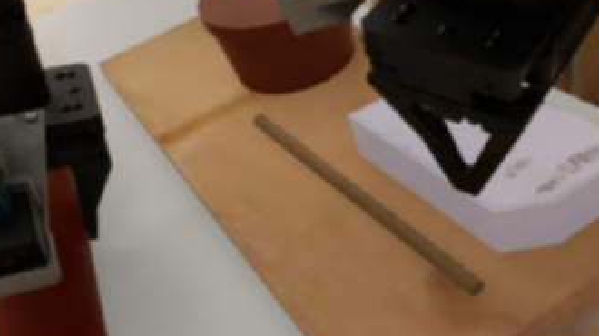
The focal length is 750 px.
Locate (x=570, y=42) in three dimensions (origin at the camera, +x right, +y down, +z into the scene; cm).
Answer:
(10.5, -4.9, 28.5)

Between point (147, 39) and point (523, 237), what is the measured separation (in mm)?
437

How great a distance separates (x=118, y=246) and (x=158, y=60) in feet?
0.661

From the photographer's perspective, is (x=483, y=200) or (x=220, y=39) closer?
(x=483, y=200)

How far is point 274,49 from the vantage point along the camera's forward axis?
51.4 centimetres

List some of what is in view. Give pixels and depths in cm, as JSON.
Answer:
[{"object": "long brown rod", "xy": [472, 287], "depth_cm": 35.3}]

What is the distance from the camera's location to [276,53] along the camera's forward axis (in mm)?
517

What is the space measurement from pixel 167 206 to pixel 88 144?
3.62 inches

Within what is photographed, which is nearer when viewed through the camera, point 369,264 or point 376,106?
point 369,264

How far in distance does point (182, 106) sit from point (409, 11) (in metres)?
0.317

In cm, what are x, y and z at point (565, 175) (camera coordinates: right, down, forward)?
(13.2, 0.3, 36.1)

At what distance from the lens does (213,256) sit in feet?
1.480

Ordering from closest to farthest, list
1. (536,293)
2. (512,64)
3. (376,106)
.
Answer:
1. (512,64)
2. (536,293)
3. (376,106)

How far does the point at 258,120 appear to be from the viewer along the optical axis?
0.512 metres

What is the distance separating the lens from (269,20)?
50.2 centimetres

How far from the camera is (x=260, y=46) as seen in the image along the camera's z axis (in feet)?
1.686

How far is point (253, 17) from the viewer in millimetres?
512

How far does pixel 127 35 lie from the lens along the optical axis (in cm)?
71.1
